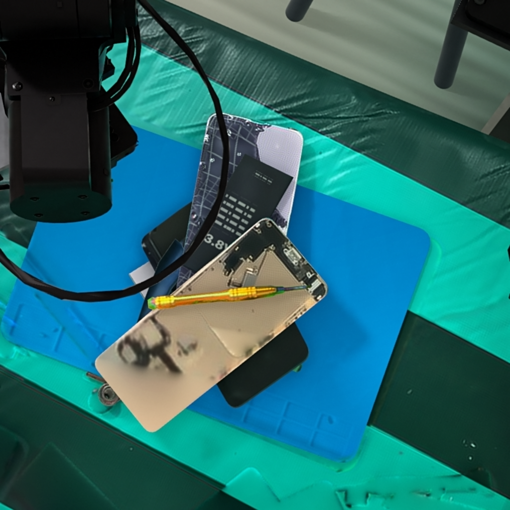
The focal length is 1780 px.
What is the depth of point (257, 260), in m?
1.320
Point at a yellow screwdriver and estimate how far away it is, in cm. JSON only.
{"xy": [155, 303], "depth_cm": 130.3}
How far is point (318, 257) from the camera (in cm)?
138.1
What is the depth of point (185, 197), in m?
1.384
